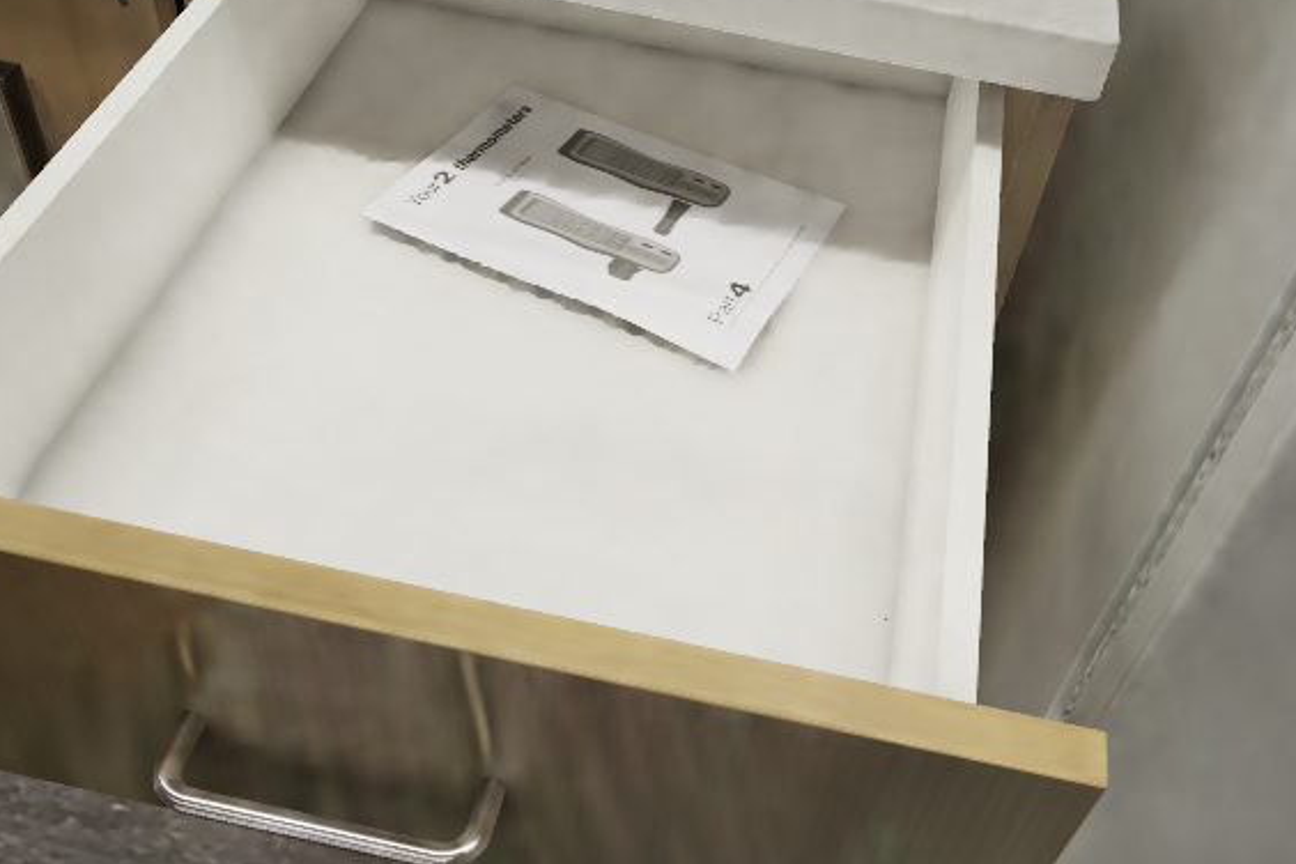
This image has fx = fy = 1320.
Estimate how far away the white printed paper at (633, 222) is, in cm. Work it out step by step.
Physical span ≈ 20.9 cm
Edge pixels: (446, 143), (791, 289)
Apparent span = √((791 − 446)² + (289 − 143)²) = 375 px
Depth = focal length × physical span ÷ apparent span = 1320 × 20.9 ÷ 375 = 73.6 cm
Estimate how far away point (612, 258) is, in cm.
66.9
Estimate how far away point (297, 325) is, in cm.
62.7
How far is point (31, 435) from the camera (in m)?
0.546
